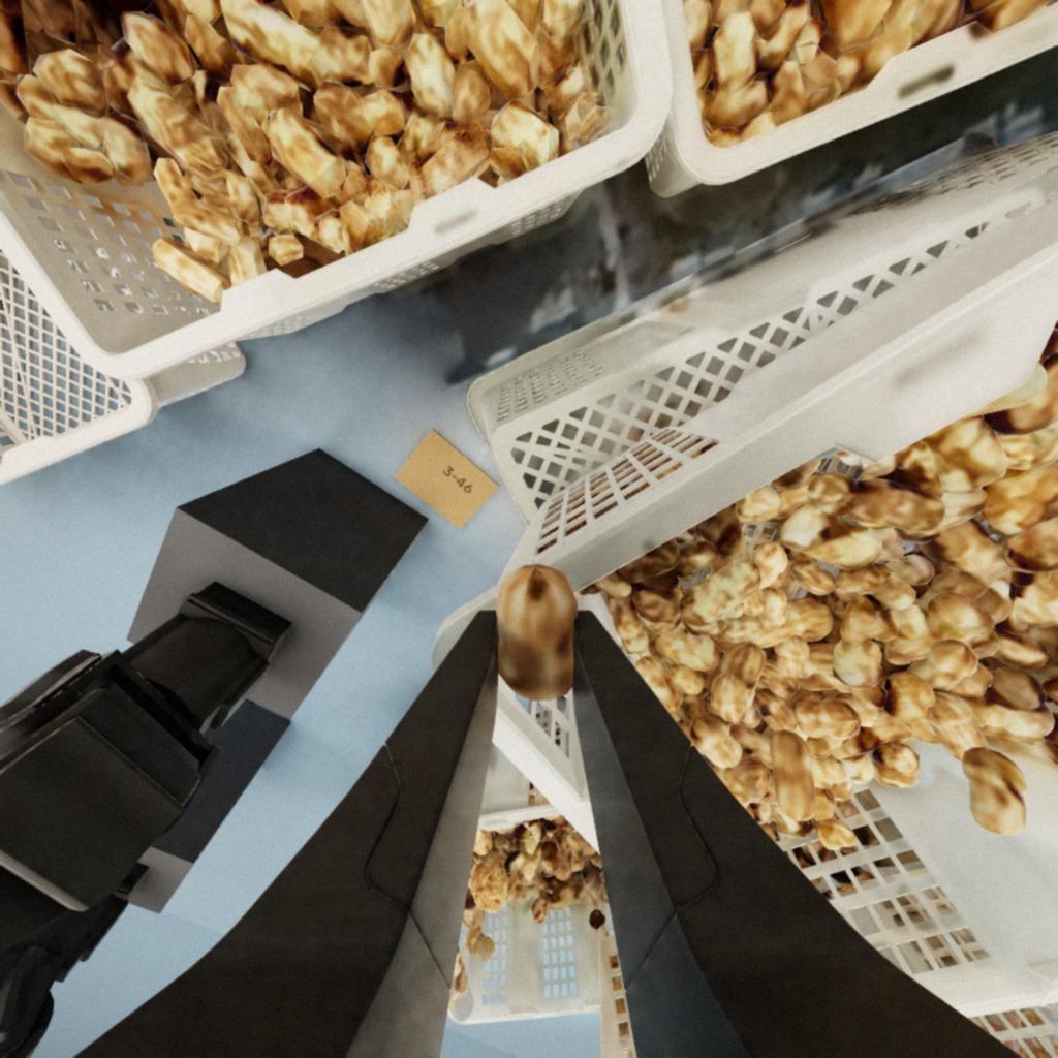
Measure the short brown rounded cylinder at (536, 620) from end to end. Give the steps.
True size ≈ 2.8 cm
Opposite edges: (536, 564), (536, 700)
Size in the image = 700 - 564 = 136 px
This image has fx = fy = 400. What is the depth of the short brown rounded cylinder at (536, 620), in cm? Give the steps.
Depth = focal length · true size / size in the image = 400 · 2.8 / 136 = 8.2 cm
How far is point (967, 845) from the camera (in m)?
0.246
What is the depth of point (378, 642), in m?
0.547
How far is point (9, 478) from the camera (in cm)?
30.6
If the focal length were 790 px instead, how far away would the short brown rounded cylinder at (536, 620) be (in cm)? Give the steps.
Depth = focal length · true size / size in the image = 790 · 2.8 / 136 = 16.3 cm
